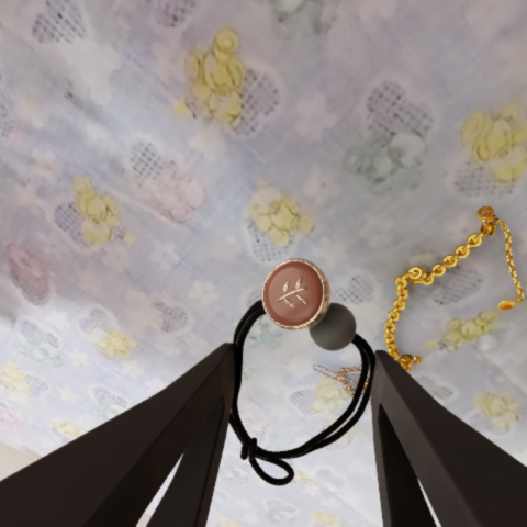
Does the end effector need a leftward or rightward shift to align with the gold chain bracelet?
right

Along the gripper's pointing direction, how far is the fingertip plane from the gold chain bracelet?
6.2 centimeters

